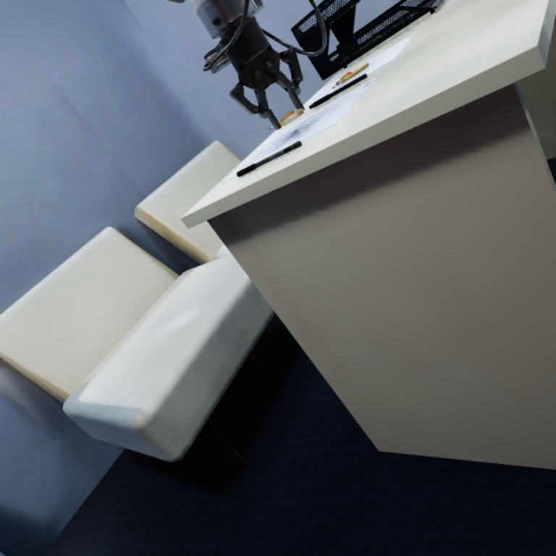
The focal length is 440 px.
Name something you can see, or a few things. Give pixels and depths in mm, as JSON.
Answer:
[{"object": "cream chair", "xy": [120, 333], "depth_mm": 1738}, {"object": "white printed sheet", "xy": [315, 121], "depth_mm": 812}, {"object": "black pen", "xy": [255, 166], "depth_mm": 760}]

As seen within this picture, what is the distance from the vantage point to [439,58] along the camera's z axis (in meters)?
0.630

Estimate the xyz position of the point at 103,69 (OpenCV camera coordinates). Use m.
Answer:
(-0.822, -0.978, 2.069)

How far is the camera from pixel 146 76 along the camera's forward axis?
7.350 feet

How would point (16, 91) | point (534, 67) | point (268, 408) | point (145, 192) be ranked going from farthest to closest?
point (145, 192)
point (16, 91)
point (268, 408)
point (534, 67)

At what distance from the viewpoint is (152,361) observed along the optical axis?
130.6 centimetres

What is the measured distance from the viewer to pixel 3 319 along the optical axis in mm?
1578

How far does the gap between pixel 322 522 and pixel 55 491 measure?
3.662 ft

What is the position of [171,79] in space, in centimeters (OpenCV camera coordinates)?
(-56.8, -106.4, 235.5)

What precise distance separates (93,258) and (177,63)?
3.873 feet

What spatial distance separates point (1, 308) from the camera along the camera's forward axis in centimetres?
159.8

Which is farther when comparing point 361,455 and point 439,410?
point 361,455

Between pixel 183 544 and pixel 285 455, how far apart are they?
36.6 cm

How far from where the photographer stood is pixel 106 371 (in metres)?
1.470

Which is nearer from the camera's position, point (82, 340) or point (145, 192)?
point (82, 340)

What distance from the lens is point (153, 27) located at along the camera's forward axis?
2246 mm

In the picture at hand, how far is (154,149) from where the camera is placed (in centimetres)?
219.5

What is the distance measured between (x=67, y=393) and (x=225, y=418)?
1.838 ft
